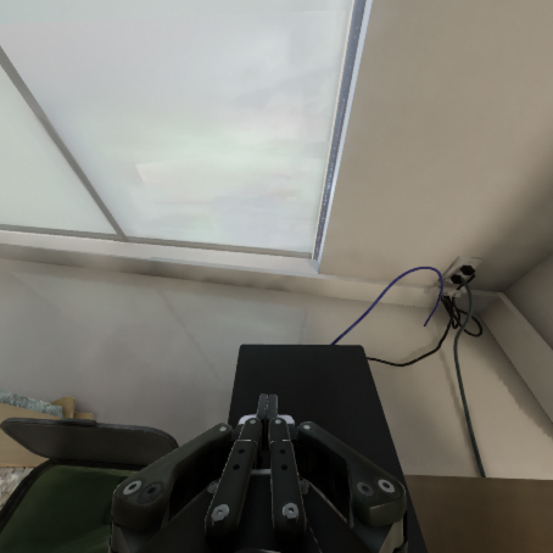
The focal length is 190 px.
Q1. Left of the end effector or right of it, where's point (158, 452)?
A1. left

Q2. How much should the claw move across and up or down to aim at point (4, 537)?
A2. left 35.9cm, then down 22.8cm

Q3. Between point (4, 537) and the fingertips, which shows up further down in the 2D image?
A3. point (4, 537)

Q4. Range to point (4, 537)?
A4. 25.9cm

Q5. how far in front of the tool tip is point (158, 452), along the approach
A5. 10.7cm

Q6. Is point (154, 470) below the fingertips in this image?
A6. yes

